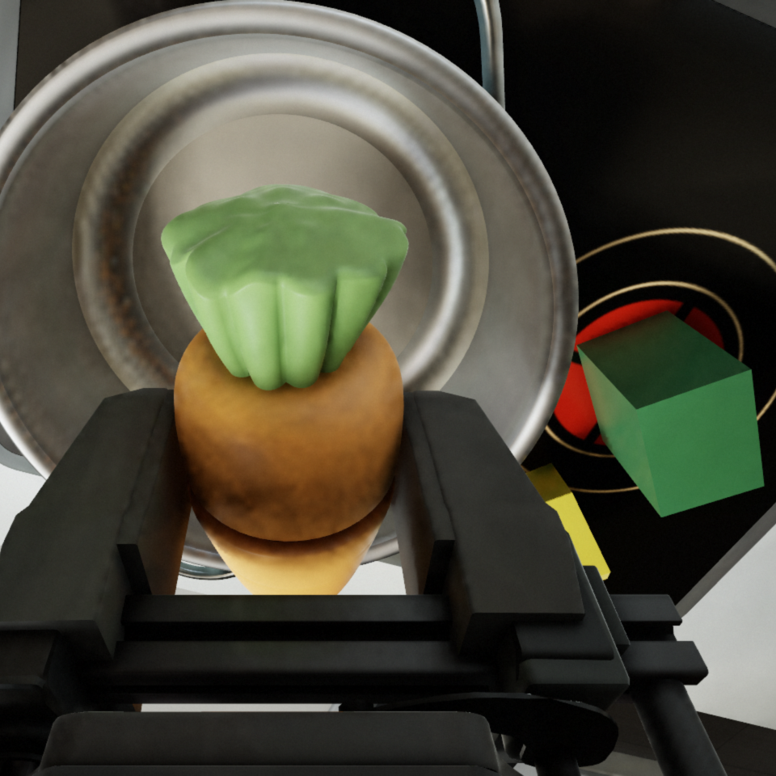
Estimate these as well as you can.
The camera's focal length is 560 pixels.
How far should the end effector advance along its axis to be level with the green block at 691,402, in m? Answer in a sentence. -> The gripper's remaining advance to be level with the green block at 691,402 is 0.026 metres.
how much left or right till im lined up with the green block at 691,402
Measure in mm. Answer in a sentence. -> Centering the tool tip on the green block at 691,402 calls for a sideways translation of 95 millimetres to the right.
